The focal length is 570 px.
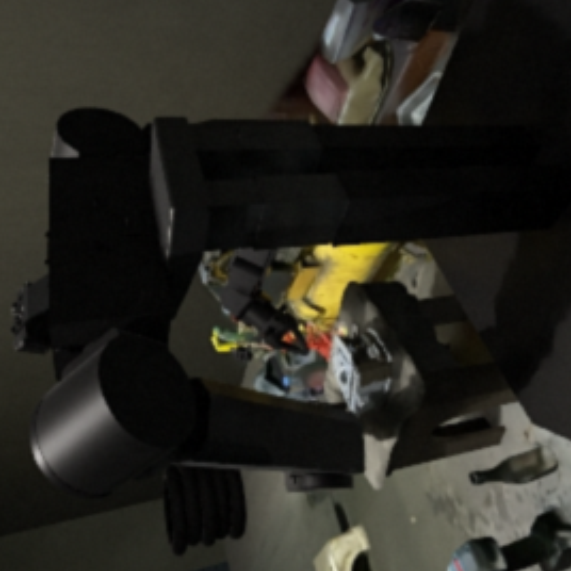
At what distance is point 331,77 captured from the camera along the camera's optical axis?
150.0 centimetres

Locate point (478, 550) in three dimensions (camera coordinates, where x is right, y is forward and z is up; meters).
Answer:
(0.353, 1.104, -0.474)

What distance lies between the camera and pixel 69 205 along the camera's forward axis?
0.674 metres

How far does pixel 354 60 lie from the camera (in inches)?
57.18

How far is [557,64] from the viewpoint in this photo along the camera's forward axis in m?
0.753

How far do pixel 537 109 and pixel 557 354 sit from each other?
0.361m

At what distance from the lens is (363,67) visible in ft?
4.673

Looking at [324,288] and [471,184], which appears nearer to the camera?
[471,184]

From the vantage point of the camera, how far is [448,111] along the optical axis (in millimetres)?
999

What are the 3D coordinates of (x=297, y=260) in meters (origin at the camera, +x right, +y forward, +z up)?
(0.032, 1.496, 0.070)

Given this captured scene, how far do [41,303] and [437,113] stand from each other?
0.744 metres

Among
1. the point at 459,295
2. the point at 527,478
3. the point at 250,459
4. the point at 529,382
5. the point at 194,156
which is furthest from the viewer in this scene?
the point at 527,478

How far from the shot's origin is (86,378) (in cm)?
54.7

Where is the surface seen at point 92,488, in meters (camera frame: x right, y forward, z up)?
(-0.177, 0.572, -0.183)

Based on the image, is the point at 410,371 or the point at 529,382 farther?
the point at 410,371

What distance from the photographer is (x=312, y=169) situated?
71.8 cm

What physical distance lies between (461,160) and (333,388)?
2.463 ft

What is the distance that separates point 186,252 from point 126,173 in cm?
17.8

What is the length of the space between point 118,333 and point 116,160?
264mm

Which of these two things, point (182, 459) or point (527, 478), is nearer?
point (182, 459)

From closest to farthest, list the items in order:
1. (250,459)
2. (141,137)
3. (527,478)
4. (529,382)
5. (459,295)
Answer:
(250,459) → (141,137) → (529,382) → (459,295) → (527,478)

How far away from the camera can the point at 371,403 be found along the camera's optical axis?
3.676ft

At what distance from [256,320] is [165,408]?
0.562 meters
